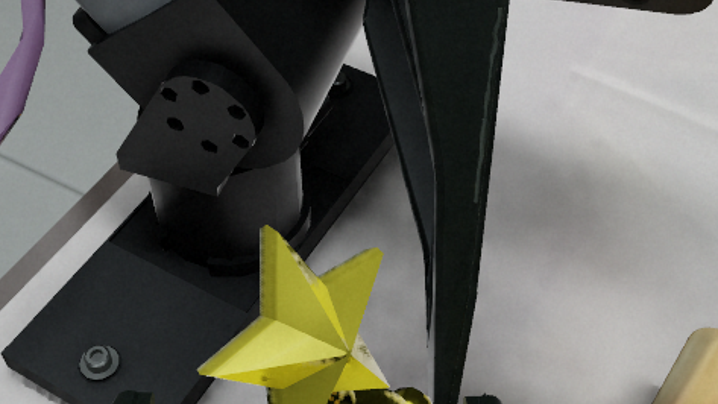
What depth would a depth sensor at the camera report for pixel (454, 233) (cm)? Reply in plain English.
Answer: It's about 13.3 centimeters away.
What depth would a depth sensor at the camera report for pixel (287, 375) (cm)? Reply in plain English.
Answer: It's about 6.5 centimeters away.
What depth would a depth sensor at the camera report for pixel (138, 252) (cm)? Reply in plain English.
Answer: It's about 41.0 centimeters away.
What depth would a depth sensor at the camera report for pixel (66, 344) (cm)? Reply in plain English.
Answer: It's about 38.0 centimeters away.
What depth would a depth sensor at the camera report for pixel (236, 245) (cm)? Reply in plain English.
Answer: It's about 39.2 centimeters away.
